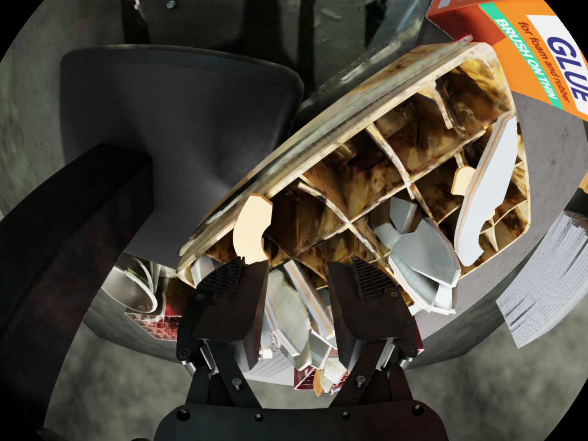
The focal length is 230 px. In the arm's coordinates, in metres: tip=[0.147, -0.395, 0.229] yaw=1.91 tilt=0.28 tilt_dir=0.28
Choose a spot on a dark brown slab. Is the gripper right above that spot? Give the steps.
Dark brown slab: at (365, 161)
Spot straight below the gripper: (297, 172)
Offset right in the image ≈ 0.082 m
Offset up in the image ≈ 0.031 m
Image right, in the arm's axes = (cos(yaw), sin(yaw)) = (cos(1.91), sin(1.91)) = (-0.333, 0.943)
Image up, in the arm's axes = (-sin(yaw), cos(yaw)) = (-0.943, -0.333)
Move = offset right × image right + offset up × image up = 0.082 × (-0.333, 0.943) + 0.031 × (-0.943, -0.333) = (-0.057, 0.067) m
Goal = tip + move = (0.147, -0.395) + (-0.057, 0.067) = (0.090, -0.328) m
Distance to move = √((-0.057)² + 0.067²) = 0.088 m
Lined up (within 0.02 m)? 0.088 ≥ 0.02, so no
